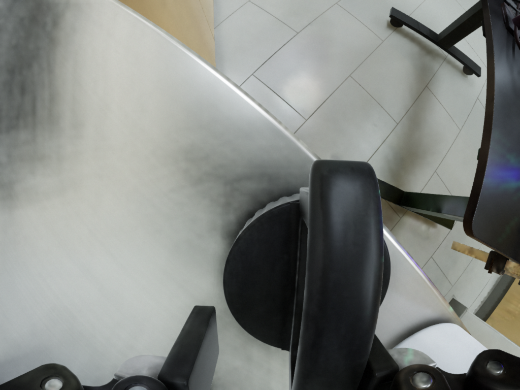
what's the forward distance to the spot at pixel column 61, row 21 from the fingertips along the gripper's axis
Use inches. The approach depth from the fingertips to the spot at pixel column 61, row 21 is about 1.3 inches.
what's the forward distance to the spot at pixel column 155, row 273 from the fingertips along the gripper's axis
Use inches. The approach depth from the fingertips to the spot at pixel column 155, row 273 is about 1.4 inches.
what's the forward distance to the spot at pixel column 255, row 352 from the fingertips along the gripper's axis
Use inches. The approach depth from the fingertips to the spot at pixel column 255, row 352 is about 1.4 inches.
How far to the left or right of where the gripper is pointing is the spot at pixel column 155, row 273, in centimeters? Measured left/right from the fingertips, the spot at pixel column 155, row 273 sits 5.8 centimeters left.
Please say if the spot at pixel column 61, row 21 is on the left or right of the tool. Relative to the end effector, the spot at pixel column 61, row 21 falls on the left.
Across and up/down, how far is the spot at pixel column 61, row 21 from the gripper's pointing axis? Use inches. Aligning the claw with the spot at pixel column 61, row 21 in the gripper's own frame takes 5.9 inches left and 6.8 inches up.
